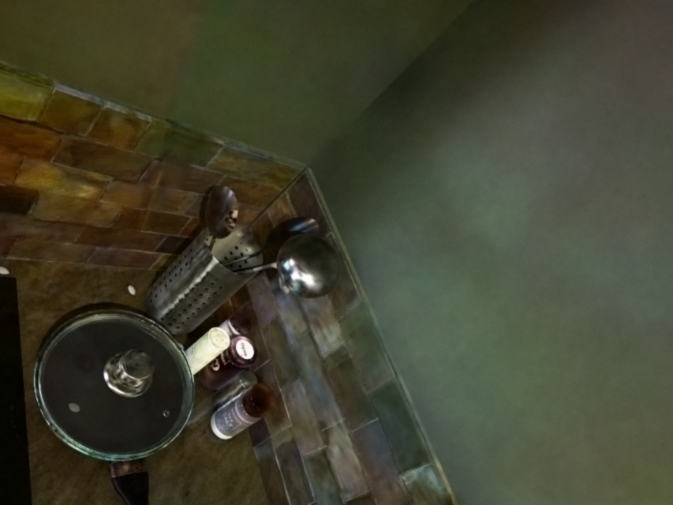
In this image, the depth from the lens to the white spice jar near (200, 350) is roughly 69.2 cm.
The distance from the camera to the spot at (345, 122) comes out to 68.5 cm.
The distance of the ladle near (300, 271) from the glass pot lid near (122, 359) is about 23.8 cm.
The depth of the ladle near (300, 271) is 58.9 cm.
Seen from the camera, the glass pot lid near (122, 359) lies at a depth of 58.1 cm.
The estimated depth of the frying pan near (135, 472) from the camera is 56.2 cm.
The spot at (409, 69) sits 63.3 cm from the camera.
